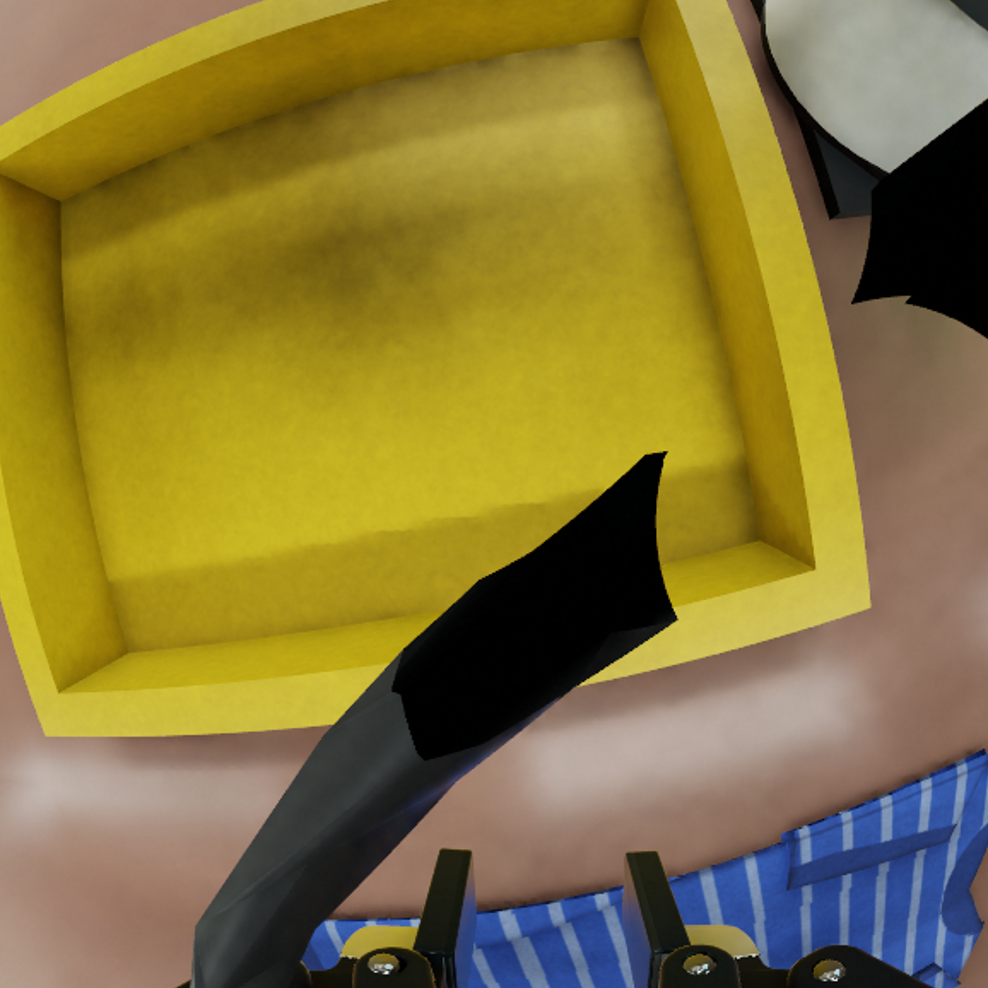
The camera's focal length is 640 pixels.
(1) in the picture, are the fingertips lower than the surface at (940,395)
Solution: Yep.
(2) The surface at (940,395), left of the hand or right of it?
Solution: Right.
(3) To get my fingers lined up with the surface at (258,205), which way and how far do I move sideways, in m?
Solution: Left by 0.140 m.
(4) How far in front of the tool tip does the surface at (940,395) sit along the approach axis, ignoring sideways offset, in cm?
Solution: 16.0 cm.
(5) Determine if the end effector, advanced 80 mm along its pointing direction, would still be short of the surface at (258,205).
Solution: Yep.
